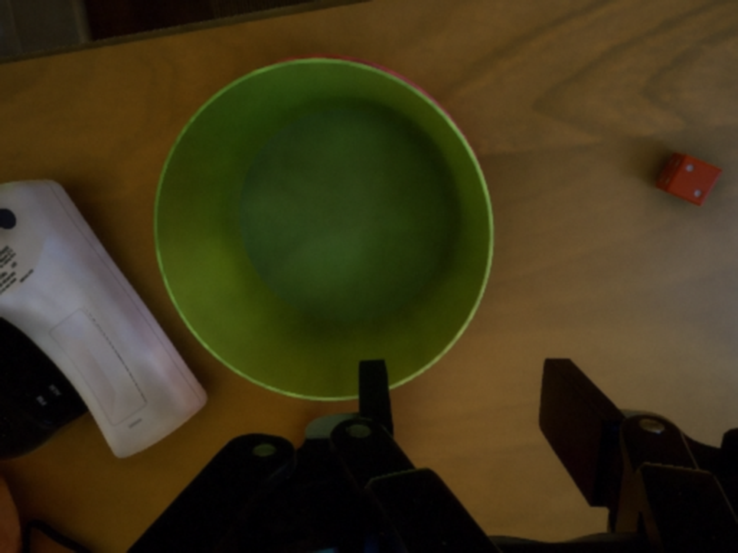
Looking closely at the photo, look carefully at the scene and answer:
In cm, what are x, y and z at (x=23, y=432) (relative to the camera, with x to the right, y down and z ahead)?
(-15.8, 7.2, 27.9)

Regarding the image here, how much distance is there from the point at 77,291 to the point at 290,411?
0.112 meters

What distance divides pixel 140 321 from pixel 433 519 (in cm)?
22.2

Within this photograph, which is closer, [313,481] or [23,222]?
[313,481]

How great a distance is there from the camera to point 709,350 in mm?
257

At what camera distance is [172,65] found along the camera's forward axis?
262 millimetres

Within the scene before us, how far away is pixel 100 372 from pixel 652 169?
0.825ft

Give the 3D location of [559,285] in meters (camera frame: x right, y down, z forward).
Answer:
(0.082, 0.004, 0.260)

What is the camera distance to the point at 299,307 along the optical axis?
0.263 m

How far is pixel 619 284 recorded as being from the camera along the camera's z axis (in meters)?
0.256

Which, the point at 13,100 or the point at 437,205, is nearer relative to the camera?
the point at 437,205

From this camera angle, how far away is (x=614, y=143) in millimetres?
241

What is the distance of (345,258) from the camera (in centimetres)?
25.5

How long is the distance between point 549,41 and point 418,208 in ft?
0.267

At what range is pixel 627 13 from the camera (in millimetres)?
229

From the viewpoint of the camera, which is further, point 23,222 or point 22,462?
point 22,462

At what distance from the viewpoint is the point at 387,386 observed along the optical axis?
14.7 cm
